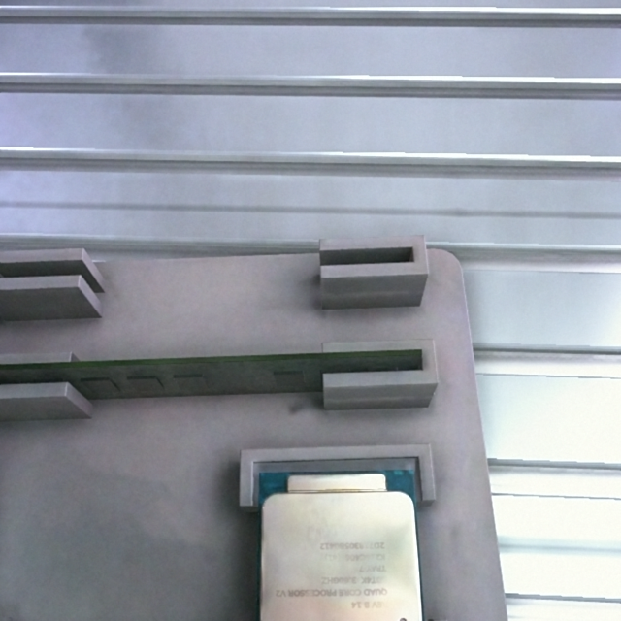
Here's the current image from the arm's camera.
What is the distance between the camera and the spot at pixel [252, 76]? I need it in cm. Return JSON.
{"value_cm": 29.3}

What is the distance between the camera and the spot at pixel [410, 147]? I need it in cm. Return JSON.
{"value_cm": 27.4}

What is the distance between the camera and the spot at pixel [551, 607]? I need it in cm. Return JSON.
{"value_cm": 21.0}

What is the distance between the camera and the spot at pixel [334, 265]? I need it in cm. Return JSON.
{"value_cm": 21.6}

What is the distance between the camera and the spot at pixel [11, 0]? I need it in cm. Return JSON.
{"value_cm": 31.6}

